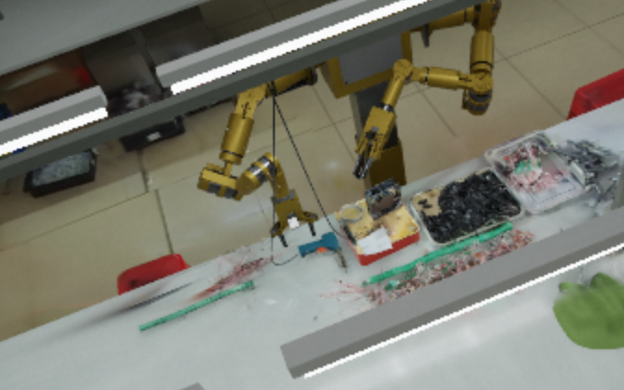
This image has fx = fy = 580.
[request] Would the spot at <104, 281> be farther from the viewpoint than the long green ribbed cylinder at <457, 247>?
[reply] Yes.
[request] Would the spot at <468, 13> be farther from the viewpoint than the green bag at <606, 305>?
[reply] Yes.
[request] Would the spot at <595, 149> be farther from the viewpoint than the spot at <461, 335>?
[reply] Yes.
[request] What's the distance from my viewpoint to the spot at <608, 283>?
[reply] 175 centimeters.
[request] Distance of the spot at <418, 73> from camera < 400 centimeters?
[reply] Yes.
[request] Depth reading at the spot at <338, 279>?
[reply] 200 centimeters.
